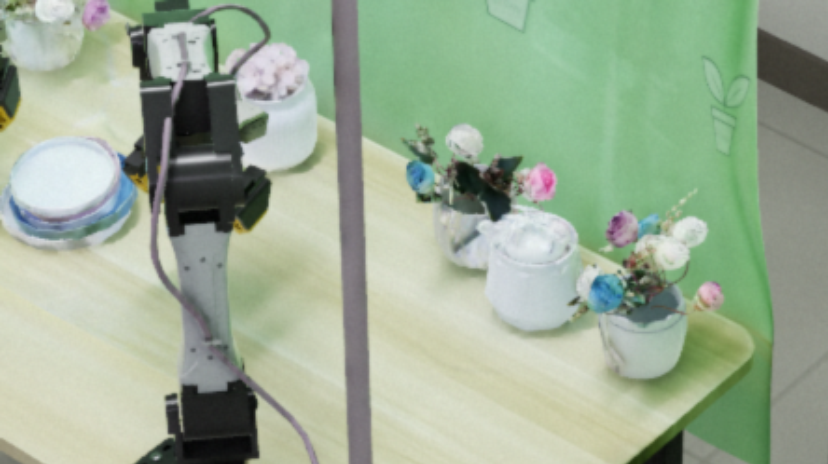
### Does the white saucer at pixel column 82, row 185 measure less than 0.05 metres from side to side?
No

